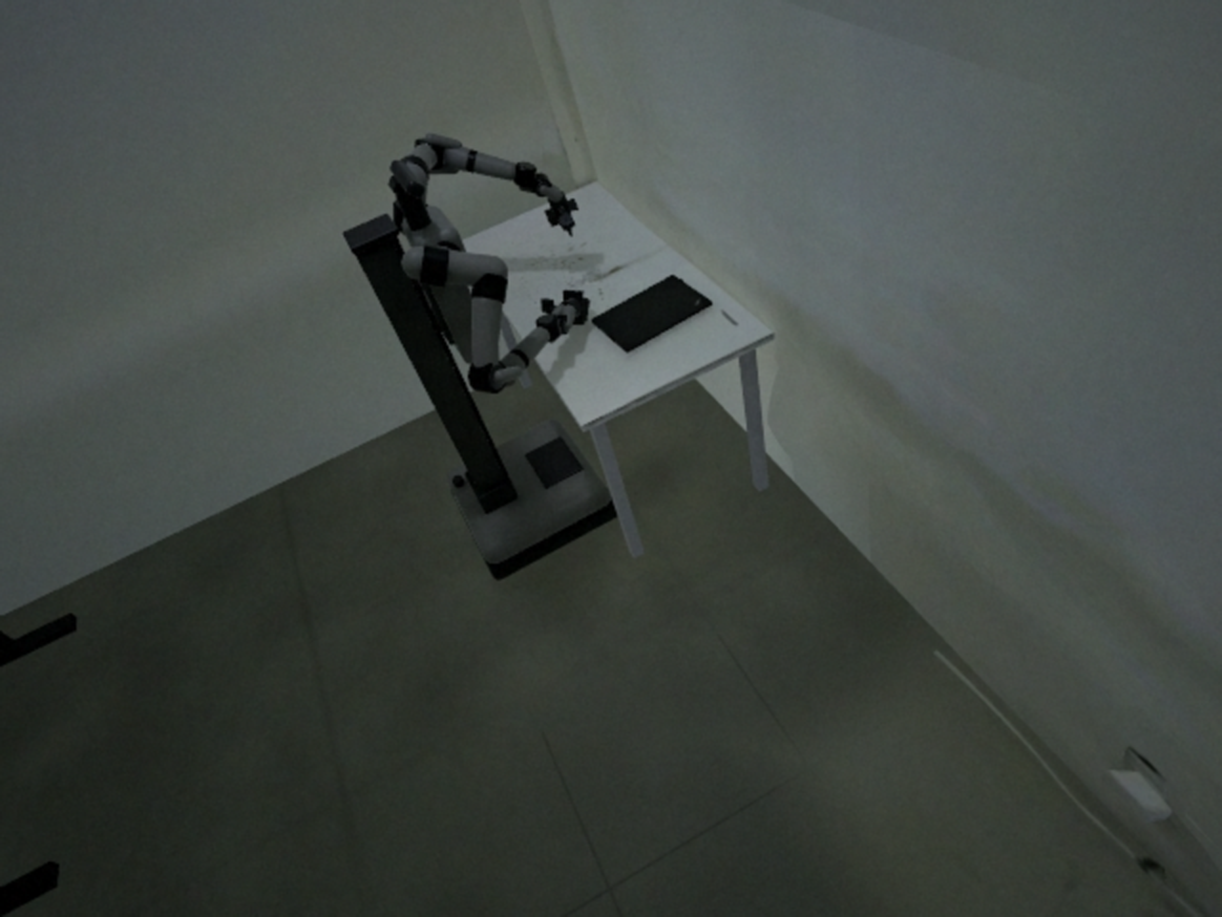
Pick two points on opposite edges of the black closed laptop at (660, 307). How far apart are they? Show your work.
True size ≈ 30.8 cm
Endpoints: (609, 336), (694, 289)
Size in the image = √((694 − 609)² + (336 − 289)²) = 97 px
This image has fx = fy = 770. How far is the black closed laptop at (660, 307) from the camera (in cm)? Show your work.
Distance from the camera = focal length × true size / size in the image = 770 × 30.8 / 97 = 244.5 cm
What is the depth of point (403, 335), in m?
2.10
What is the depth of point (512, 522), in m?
2.56
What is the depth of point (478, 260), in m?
1.91
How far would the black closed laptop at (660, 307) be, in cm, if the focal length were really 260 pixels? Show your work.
Distance from the camera = focal length × true size / size in the image = 260 × 30.8 / 97 = 82.6 cm
